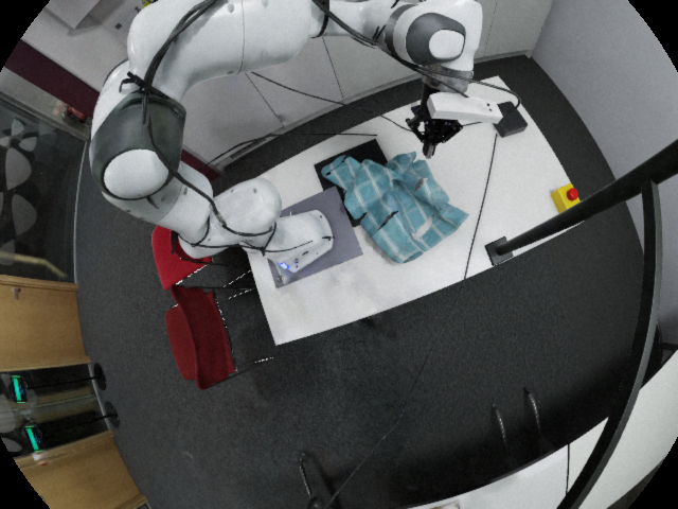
Operator: Checking: how far is pixel (x=225, y=186) from the blue cloth at (x=372, y=194)? No need to be exact. Write numbers in words.
Robot: sixty inches
Operator: How much distance separates the camera from pixel (x=225, y=226)? No need to be exact. Write numbers in words.
Robot: seventeen inches
Operator: Please report the distance between the lens and the blue cloth at (x=372, y=194). No need to be exact. Write numbers in words.
Robot: thirty inches
Operator: Tell me the distance from the viewpoint to pixel (x=200, y=267). No need to be exact. Write numbers in words.
Robot: fifty-two inches
